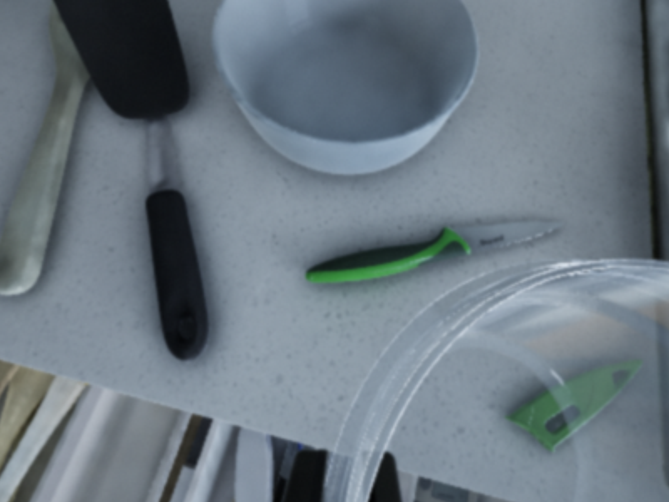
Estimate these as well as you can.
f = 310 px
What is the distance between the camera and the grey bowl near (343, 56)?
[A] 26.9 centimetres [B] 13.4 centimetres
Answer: A
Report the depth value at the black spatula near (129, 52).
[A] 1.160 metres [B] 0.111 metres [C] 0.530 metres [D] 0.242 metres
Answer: D
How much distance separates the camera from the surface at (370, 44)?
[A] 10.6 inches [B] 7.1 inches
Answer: A
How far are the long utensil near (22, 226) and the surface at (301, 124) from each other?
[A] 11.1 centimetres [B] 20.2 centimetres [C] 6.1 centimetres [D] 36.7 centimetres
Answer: B
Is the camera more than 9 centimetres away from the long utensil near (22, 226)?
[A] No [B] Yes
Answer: B
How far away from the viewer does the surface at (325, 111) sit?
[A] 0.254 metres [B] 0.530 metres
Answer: A
